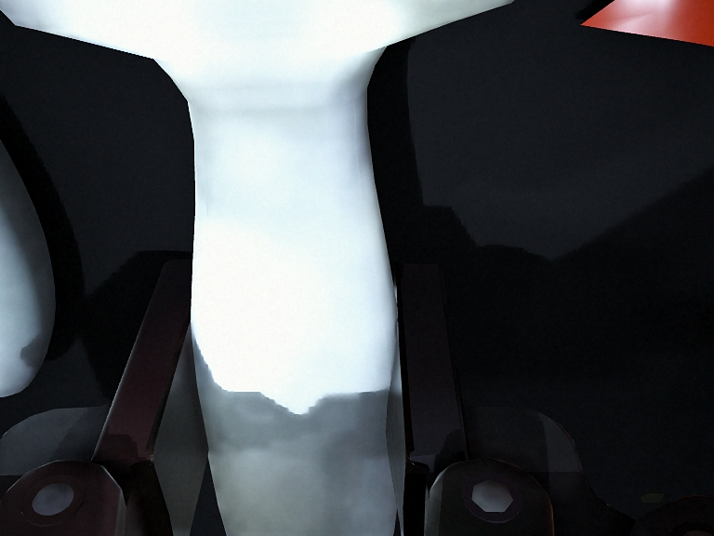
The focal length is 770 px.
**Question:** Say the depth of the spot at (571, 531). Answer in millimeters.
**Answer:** Roughly 76mm.

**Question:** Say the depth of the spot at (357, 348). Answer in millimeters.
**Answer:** Roughly 96mm.

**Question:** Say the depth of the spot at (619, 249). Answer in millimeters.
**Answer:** Roughly 144mm.

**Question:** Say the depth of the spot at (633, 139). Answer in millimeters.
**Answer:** Roughly 127mm.

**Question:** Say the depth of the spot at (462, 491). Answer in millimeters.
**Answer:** Roughly 74mm.

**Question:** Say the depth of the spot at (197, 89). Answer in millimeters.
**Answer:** Roughly 74mm.

